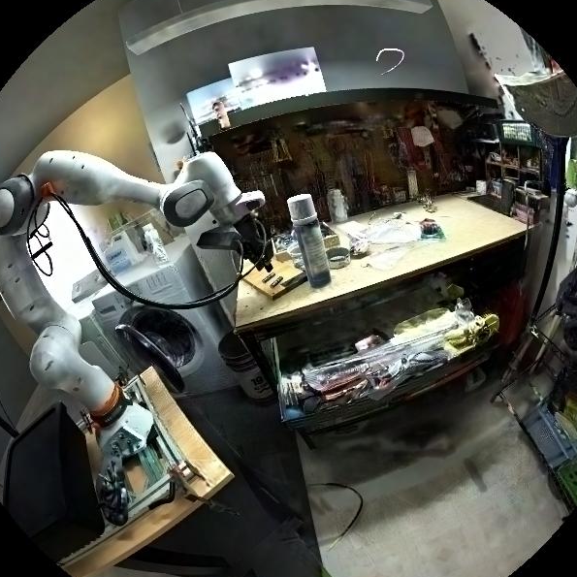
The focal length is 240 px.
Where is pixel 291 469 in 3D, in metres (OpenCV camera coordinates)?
(0.014, 0.928, 1.015)

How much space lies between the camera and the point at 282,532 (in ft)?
2.185

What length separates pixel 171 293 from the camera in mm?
1187

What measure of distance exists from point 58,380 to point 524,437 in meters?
1.817

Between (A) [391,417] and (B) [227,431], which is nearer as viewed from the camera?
(A) [391,417]

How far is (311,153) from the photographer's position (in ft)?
3.221

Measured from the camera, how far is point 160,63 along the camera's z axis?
67.3cm

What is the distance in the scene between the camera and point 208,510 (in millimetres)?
859

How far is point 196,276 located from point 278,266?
74.7 cm

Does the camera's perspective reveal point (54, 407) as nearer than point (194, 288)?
Yes

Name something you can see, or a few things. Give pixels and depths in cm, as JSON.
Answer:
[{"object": "washing machine door", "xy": [132, 343], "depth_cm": 105.1}, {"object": "flat whitish sheet", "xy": [376, 258], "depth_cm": 72.8}, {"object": "small white jug", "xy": [161, 250], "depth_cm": 111.0}, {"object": "black tote", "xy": [58, 439], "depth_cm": 35.2}, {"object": "large white jug", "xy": [124, 251], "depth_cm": 141.2}]

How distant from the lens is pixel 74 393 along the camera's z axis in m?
0.373

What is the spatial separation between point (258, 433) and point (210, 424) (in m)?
0.354

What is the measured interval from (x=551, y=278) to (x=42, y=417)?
92.23 inches

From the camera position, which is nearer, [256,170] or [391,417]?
[256,170]

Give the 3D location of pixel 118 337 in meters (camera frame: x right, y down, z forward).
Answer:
(-0.950, 0.268, 1.121)

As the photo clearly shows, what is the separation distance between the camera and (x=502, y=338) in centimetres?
96.6

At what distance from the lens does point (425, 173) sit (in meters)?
1.072
